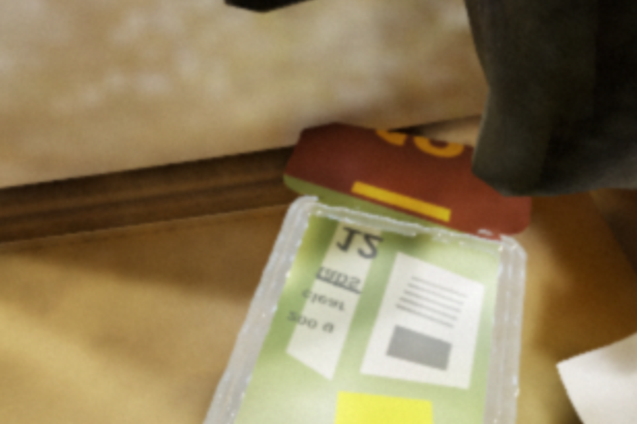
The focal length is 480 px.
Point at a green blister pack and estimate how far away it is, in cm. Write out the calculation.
Position in the image: (412, 402)
Opposite edges: (258, 286), (518, 371)
Size in the image = √((518 − 258)² + (371 − 286)²) = 274 px
Physical size ≈ 8.8 cm
Depth = focal length × physical size / size in the image = 480 × 8.8 / 274 = 15.4 cm
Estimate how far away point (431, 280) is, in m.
0.165
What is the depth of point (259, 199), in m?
0.227
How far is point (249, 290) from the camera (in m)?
0.190
